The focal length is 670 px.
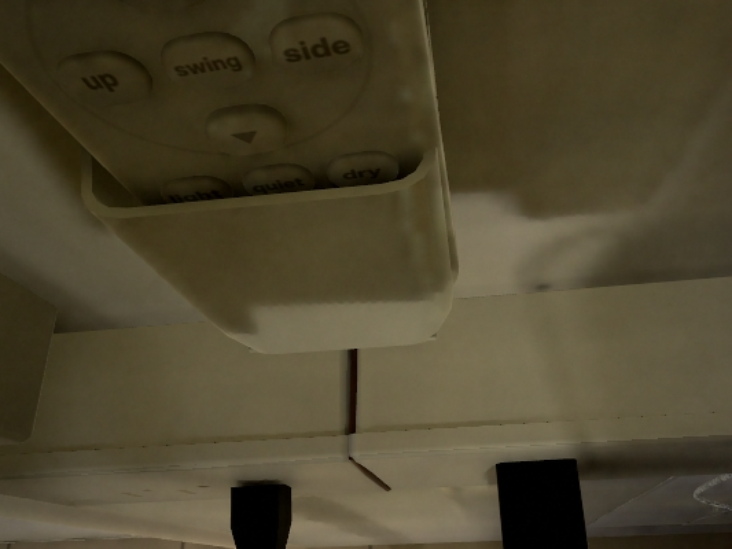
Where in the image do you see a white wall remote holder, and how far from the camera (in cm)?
(371, 290), 11.7 cm

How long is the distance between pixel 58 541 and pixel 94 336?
1495mm

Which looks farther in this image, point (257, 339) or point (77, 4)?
point (257, 339)

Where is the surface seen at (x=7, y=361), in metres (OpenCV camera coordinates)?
(-0.091, 0.022, 0.173)

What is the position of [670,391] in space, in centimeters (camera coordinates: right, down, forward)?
(7.9, 3.0, 16.9)

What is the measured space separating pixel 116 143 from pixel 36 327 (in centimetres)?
11.9

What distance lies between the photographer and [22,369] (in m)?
0.178

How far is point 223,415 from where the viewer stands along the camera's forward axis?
19.2cm

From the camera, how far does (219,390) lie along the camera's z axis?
195mm

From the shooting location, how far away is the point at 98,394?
0.662 ft

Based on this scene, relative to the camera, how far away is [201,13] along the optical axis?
67mm

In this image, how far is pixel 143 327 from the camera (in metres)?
0.209

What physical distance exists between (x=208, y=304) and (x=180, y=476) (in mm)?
97

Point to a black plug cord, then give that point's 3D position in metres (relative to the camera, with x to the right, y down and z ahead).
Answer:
[264,508], at (-0.031, 0.071, 0.204)

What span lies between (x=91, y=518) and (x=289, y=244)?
660mm

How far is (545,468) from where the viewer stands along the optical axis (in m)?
0.181

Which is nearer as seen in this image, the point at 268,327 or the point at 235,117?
the point at 235,117

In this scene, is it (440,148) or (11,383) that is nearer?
(440,148)

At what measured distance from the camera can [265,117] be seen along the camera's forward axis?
7.9 cm
